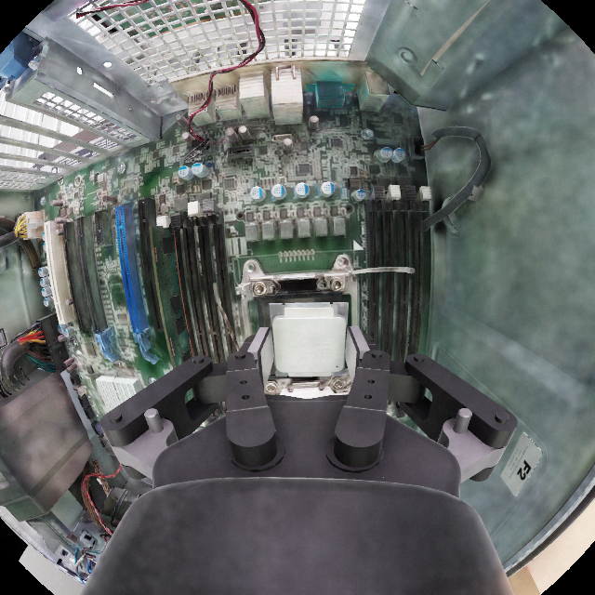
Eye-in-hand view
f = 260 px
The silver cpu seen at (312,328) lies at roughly 15 cm from the camera.
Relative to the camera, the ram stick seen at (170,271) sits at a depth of 15 cm.
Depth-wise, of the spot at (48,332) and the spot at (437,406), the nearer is the spot at (437,406).
